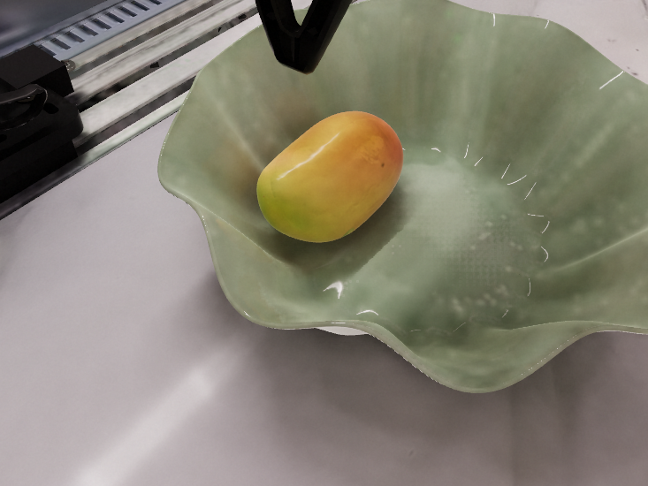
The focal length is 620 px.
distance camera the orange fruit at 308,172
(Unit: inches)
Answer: 10.5 inches
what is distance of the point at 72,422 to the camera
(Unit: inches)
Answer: 9.6 inches
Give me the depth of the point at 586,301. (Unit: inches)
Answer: 10.0 inches
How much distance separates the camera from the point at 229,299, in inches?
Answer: 8.3 inches
